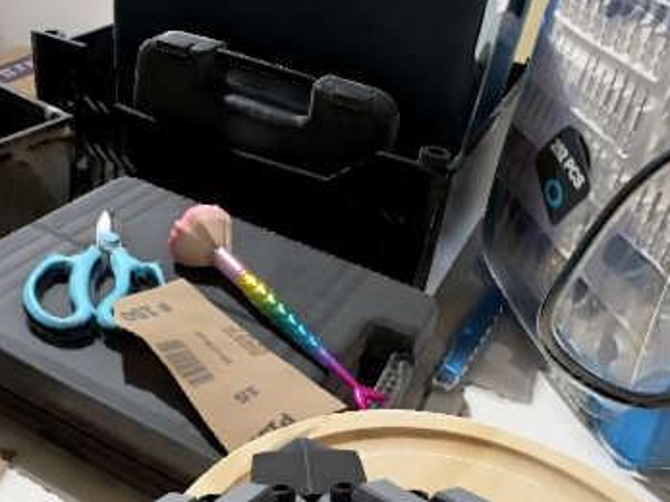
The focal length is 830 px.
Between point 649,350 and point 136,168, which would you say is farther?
point 136,168

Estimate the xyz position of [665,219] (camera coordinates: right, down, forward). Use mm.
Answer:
(200, -20, 517)

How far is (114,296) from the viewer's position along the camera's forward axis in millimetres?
510

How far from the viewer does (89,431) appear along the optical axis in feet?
1.515

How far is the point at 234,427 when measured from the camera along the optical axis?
0.438 m

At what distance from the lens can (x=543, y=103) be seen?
64.4cm

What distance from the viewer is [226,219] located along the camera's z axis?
0.576 metres

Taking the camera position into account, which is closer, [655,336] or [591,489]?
[591,489]

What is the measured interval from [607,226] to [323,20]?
30.5 cm

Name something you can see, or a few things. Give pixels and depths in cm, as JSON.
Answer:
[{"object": "small black case", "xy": [194, 64], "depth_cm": 64.6}]

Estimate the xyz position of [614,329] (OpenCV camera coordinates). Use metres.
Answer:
(0.181, 0.051, 0.553)

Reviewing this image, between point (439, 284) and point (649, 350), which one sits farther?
point (439, 284)

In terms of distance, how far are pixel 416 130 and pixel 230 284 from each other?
0.679 feet

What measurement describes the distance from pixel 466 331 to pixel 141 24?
375 mm

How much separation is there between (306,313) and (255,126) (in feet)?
0.573

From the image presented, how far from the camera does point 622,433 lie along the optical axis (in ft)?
1.829

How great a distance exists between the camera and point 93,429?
45.9 centimetres

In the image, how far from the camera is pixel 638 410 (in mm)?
544
